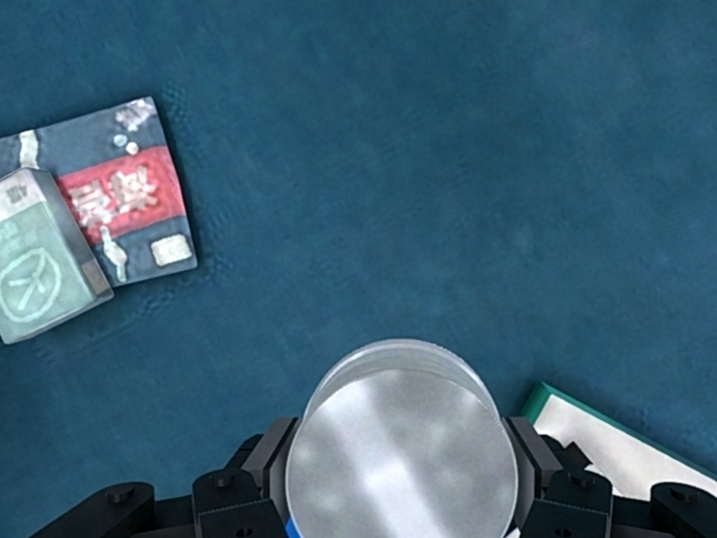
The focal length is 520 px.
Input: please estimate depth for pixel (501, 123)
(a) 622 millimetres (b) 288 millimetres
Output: b
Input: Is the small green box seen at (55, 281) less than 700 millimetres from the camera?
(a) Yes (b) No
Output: a
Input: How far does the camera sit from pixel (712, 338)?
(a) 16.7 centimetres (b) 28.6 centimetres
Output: b
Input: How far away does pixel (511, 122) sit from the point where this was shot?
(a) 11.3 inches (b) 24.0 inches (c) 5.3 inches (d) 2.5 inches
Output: a
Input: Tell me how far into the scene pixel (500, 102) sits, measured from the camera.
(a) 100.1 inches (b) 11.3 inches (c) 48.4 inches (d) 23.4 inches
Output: b
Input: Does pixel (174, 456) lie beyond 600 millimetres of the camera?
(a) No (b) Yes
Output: a
